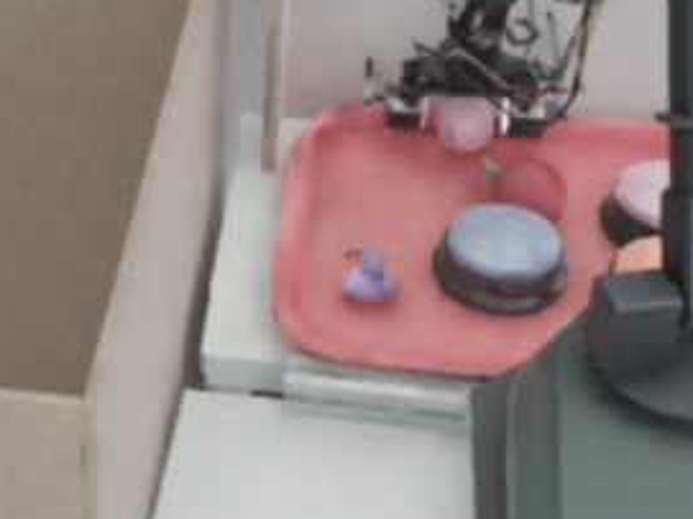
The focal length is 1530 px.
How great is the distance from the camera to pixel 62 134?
1.229m

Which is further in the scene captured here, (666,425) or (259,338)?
(259,338)

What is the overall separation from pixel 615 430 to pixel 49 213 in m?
0.628

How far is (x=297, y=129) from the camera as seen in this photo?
1.195 meters

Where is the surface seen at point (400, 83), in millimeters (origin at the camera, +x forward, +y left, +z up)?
(1122, -38, 128)

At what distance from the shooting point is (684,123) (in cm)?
76.2

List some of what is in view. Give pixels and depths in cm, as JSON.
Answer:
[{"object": "red plush vegetable", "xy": [535, 175], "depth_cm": 107.3}, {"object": "blue button", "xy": [522, 251], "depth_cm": 101.4}]

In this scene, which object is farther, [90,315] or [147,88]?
[90,315]

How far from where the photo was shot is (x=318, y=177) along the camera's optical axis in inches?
44.59

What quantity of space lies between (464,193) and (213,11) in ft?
0.762

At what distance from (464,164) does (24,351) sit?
461 mm

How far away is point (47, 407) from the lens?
0.646 metres

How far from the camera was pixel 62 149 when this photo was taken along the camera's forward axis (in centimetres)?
123.8

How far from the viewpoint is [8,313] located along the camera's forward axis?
4.423ft

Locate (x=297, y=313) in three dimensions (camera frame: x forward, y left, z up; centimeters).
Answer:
(100.5, 3.2, -3.5)

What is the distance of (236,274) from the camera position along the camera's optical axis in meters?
1.045

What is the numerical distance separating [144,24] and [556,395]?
0.503 metres

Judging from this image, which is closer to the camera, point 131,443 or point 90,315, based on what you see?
point 131,443
